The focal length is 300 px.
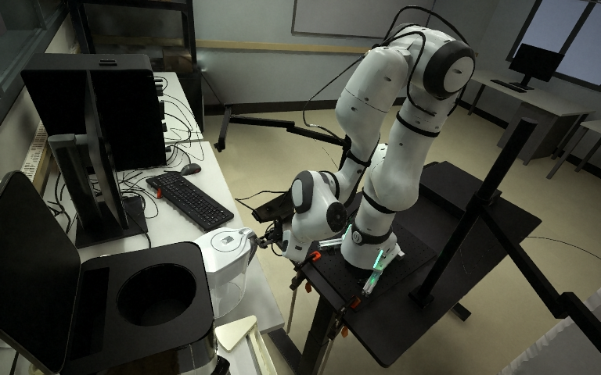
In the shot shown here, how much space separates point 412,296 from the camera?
39.38 inches

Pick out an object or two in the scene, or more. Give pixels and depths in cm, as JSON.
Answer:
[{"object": "black keyboard", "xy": [181, 198], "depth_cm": 136.7}, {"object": "computer monitor", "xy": [112, 225], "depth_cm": 120.6}]

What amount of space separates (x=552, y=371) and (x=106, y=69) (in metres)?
1.805

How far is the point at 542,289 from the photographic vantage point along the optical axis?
0.569 m

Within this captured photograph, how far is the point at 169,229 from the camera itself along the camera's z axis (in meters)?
1.248

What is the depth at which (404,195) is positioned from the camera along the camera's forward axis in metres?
0.763

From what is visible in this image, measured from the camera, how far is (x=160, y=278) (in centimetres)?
54.8

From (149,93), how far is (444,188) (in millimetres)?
1442

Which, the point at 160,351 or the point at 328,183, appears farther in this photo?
the point at 328,183

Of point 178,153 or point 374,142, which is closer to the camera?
point 374,142

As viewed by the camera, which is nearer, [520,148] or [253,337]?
[520,148]

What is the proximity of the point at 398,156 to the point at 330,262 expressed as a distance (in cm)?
47.5

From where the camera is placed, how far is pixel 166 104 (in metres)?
2.188

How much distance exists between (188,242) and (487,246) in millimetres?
1212

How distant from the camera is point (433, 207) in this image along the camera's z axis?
4.739 feet

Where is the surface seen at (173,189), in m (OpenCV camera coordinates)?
(-0.587, 0.009, 1.407)

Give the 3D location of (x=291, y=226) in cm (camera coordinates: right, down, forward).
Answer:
(-2.3, 10.2, 78.9)

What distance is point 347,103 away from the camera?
645 millimetres
